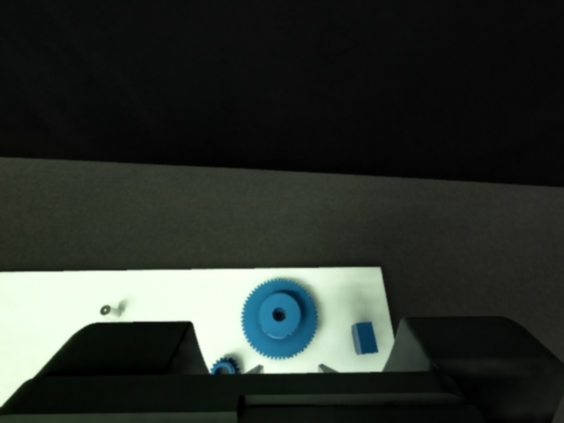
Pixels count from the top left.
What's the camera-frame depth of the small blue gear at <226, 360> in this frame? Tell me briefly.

Approximately 21.3cm.

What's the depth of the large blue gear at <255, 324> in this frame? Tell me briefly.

Approximately 22.6cm.

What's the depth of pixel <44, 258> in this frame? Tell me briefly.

Approximately 26.9cm.

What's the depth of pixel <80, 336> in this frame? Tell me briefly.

Approximately 4.6cm.

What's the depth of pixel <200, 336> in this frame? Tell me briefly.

Approximately 23.1cm.

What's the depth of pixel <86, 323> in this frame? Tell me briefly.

Approximately 23.5cm.

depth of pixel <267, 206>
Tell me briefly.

Approximately 29.8cm.

